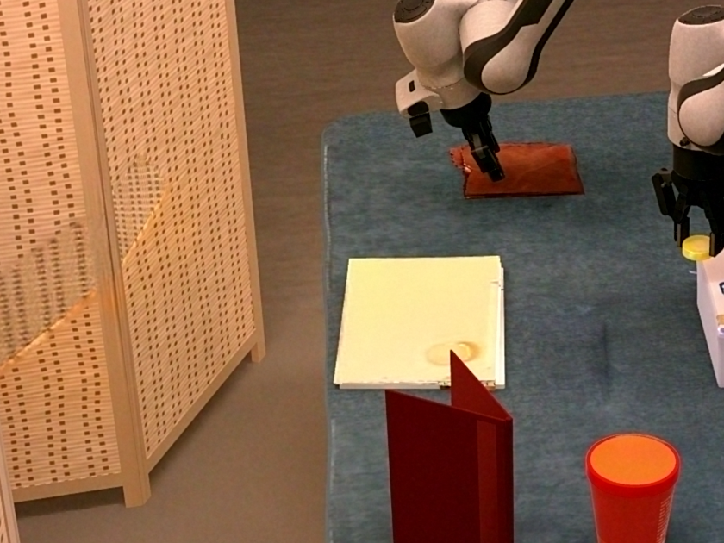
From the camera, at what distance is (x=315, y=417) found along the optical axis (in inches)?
170.98

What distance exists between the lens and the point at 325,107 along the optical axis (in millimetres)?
5361

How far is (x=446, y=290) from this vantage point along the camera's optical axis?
3286mm

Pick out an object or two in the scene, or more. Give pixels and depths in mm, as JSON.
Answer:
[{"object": "red certificate folder", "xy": [428, 465], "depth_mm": 2723}]

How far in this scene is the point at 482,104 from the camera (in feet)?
11.001

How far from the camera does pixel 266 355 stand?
452.3 cm

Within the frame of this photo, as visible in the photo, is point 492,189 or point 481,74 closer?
point 481,74

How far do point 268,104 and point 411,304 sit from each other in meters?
2.184

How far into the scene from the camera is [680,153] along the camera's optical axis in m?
3.022

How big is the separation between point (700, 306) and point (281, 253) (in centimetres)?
173.6

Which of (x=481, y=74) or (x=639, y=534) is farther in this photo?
(x=481, y=74)

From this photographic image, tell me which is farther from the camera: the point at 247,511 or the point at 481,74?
the point at 247,511

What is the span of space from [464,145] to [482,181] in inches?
4.88

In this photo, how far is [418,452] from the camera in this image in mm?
2720

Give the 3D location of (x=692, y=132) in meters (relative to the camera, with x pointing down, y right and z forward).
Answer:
(-0.170, 0.405, 2.859)

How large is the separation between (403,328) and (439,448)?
1.748ft

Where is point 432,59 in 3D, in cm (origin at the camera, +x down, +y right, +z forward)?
(-29.5, 9.8, 326.1)

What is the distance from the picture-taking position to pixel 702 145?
2.863 m
